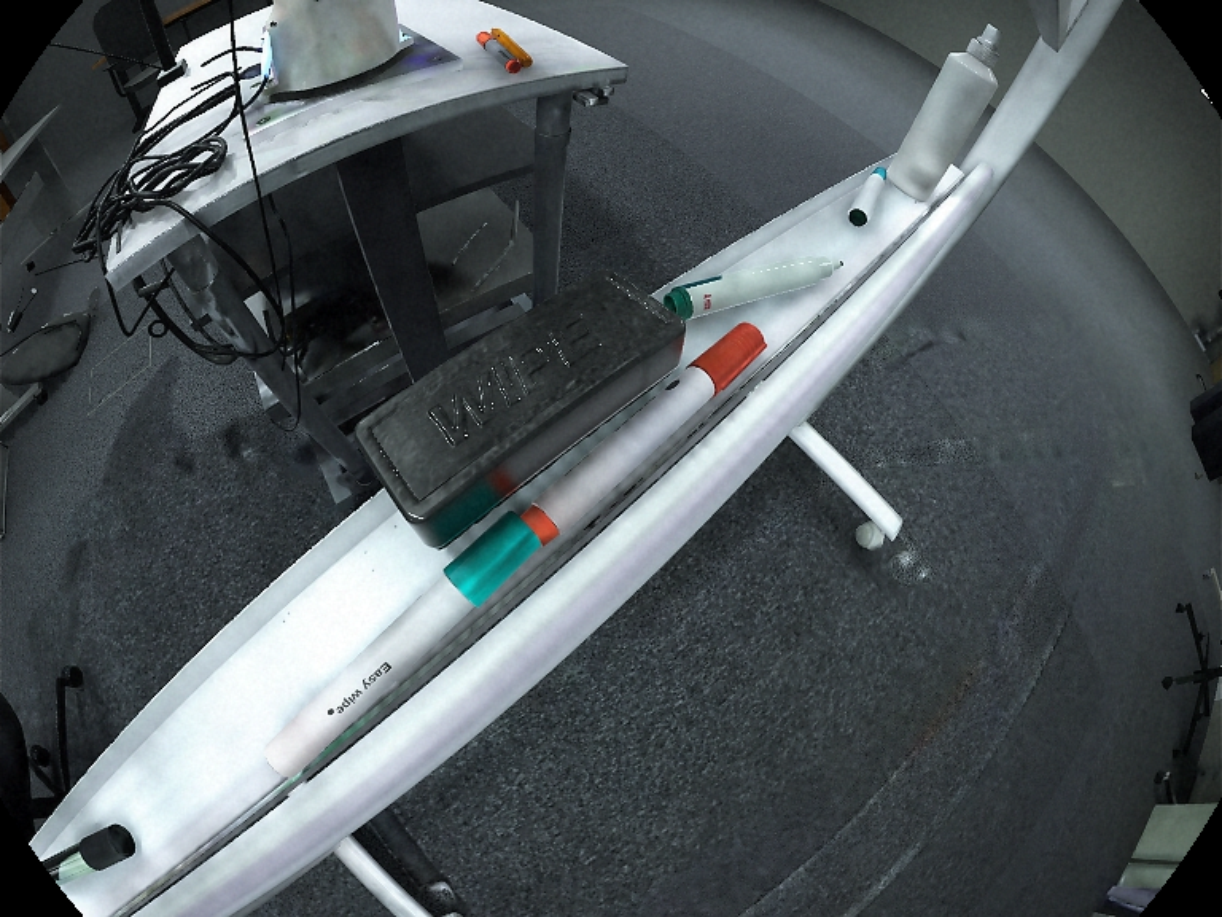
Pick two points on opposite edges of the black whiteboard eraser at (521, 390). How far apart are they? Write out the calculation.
Real size ≈ 5.4 cm
Opposite edges: (482, 337), (568, 452)
Size in pixels = √((568 − 482)² + (452 − 337)²) = 144 px
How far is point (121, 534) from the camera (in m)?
0.801
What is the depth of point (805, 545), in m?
1.018
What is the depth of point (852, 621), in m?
0.954
